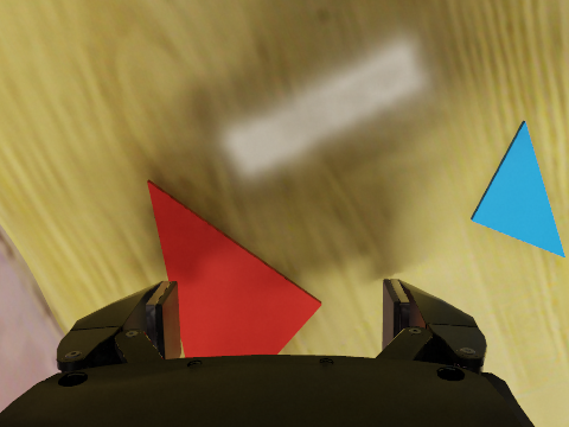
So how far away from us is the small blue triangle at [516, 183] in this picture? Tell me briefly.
219 mm or so.

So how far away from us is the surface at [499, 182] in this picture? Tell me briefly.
219 mm or so.

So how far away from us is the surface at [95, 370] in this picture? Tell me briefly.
111 mm or so.

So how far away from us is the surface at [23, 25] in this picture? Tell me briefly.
207 mm or so.

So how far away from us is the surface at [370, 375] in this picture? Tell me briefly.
103 mm or so.

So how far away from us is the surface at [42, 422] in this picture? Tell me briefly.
93 mm or so.

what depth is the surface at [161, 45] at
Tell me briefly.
Estimated at 208 mm.

